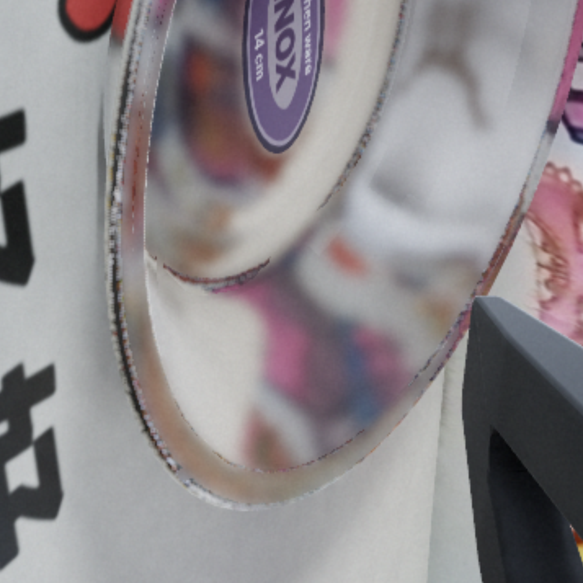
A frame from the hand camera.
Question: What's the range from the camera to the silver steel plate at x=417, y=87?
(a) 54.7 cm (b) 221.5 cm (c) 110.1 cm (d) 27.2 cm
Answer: d

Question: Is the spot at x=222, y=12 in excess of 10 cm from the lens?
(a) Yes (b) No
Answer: a

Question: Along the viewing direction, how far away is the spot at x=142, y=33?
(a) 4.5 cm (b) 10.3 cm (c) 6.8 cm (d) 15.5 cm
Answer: d

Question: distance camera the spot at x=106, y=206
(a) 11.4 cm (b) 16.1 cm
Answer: b

